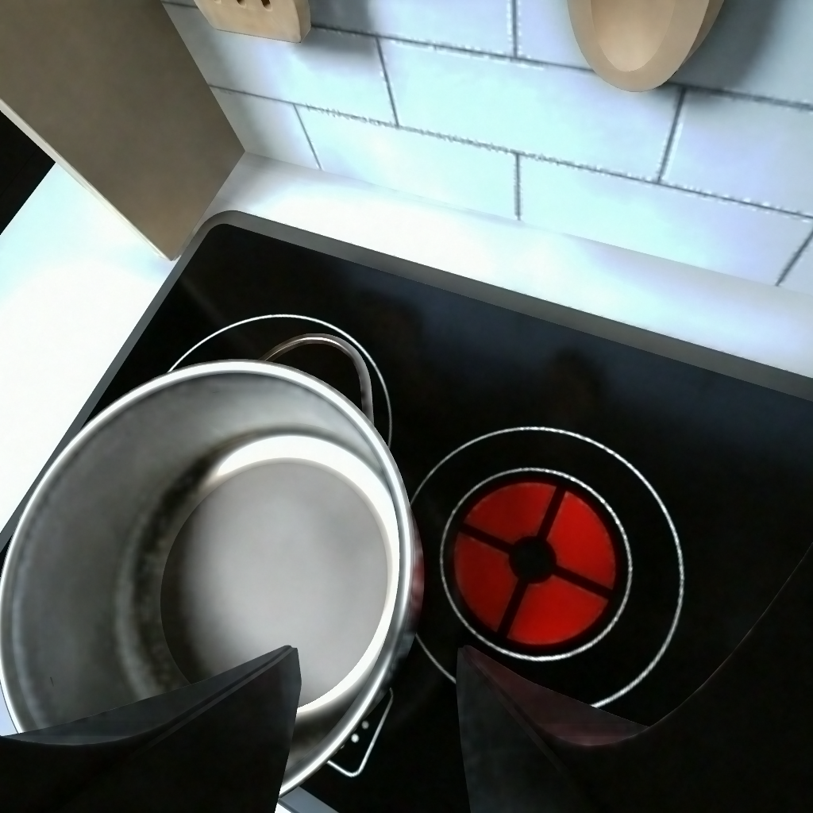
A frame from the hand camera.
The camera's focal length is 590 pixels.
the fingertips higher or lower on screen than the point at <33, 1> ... lower
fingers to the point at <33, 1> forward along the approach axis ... 5.6 inches
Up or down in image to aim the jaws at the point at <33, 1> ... up
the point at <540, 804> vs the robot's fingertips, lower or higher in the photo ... lower
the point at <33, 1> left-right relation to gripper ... left
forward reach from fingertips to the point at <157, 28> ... 7.4 inches
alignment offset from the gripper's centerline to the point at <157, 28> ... left 3.6 inches and up 5.0 inches
